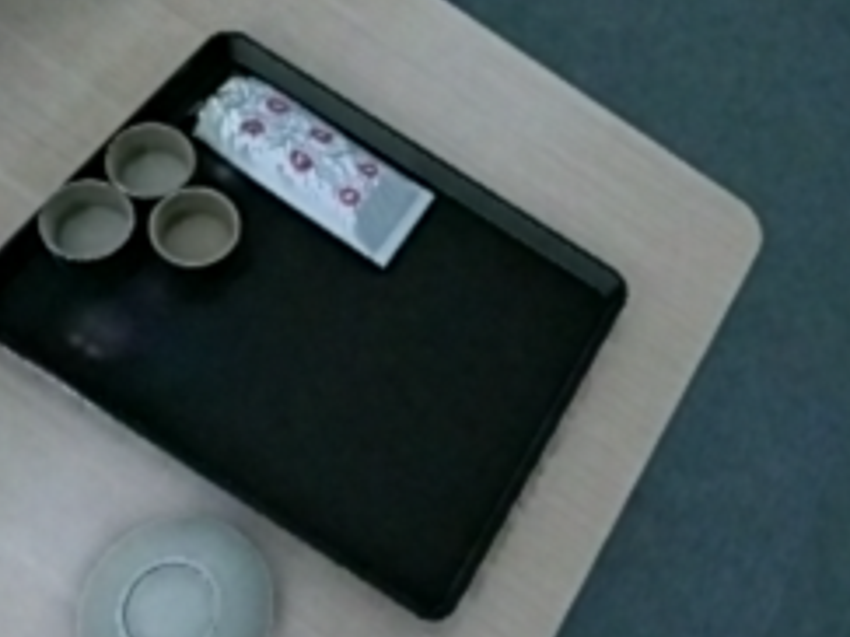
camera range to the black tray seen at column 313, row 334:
24.3 inches
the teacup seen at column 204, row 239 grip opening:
2.3 inches
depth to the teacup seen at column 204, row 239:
24.4 inches
